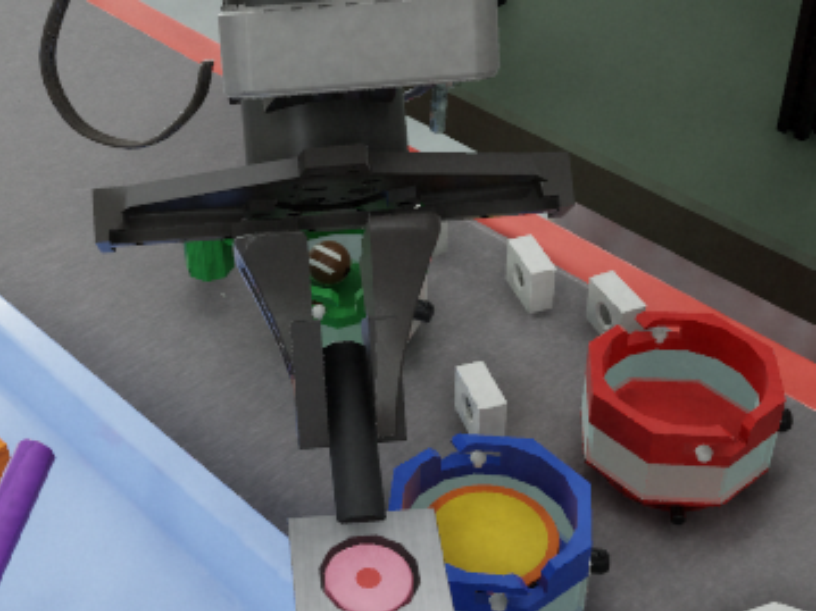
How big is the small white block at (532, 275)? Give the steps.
Physical size ~ 3.9 cm
Edges: (509, 241), (552, 305)
Size in the image = sqrt((552 - 509)**2 + (305 - 241)**2) = 77 px
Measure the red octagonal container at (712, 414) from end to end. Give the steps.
Physical size ~ 8.7 cm
Edges: (586, 357), (770, 462)
Size in the image = sqrt((770 - 586)**2 + (462 - 357)**2) = 212 px
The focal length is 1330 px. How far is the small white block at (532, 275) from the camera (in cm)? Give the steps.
Distance from the camera = focal length * physical size / size in the image = 1330 * 3.9 / 77 = 67.4 cm
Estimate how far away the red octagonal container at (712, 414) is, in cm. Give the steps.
Distance from the camera = focal length * physical size / size in the image = 1330 * 8.7 / 212 = 54.6 cm
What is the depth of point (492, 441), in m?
0.54
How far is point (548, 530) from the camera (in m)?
0.52
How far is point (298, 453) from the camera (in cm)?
61.6
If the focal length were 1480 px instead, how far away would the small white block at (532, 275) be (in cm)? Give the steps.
Distance from the camera = focal length * physical size / size in the image = 1480 * 3.9 / 77 = 75.0 cm
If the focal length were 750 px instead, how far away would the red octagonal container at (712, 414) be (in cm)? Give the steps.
Distance from the camera = focal length * physical size / size in the image = 750 * 8.7 / 212 = 30.8 cm
